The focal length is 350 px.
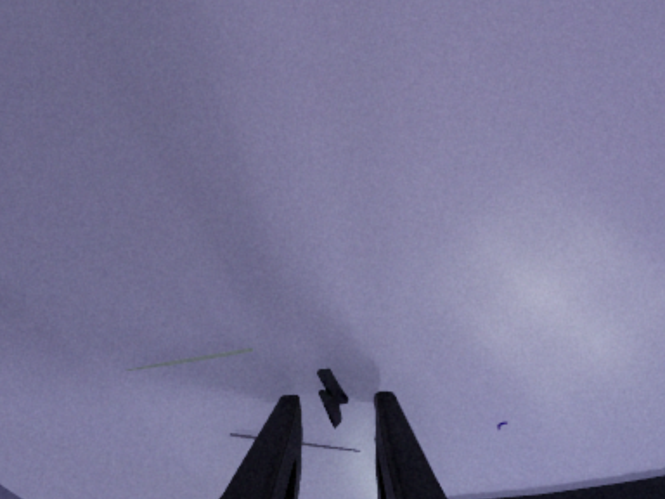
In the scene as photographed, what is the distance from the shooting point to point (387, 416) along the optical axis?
0.081 meters

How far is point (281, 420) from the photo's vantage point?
81 mm

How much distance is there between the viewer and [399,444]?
0.235ft

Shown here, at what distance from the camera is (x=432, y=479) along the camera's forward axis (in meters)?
0.062

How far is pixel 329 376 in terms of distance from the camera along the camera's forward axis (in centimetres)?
9.1

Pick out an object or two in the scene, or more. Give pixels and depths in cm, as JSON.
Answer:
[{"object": "black angular scrap", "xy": [331, 394], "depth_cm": 9.4}]

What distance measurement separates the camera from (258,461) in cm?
6.7

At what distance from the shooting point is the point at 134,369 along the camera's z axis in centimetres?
9.4

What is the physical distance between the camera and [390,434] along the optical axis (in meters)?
0.075
